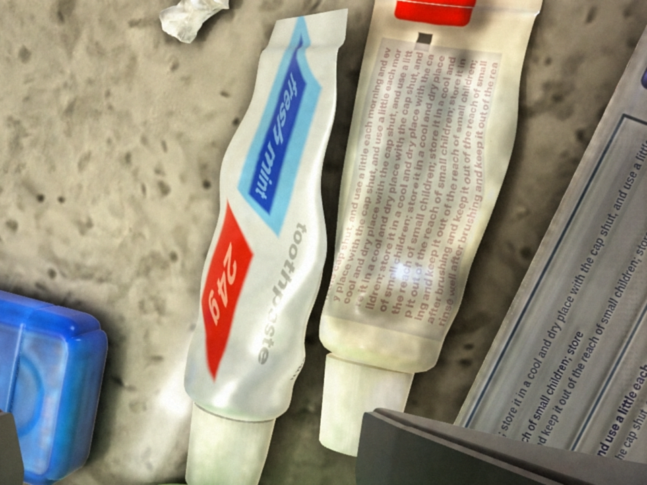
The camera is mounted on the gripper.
Q: In which direction and by how much should the end effector translate sideways to align with the crumpled scrap at (187, 20)?
A: left: 0.3 cm
Q: Along the direction of approach, how far does the crumpled scrap at (187, 20) lie ahead of the tips?
A: 11.0 cm
Q: Estimate the left/right move needed to align the gripper with the toothpaste tube at (270, 176).
A: right: 1.4 cm
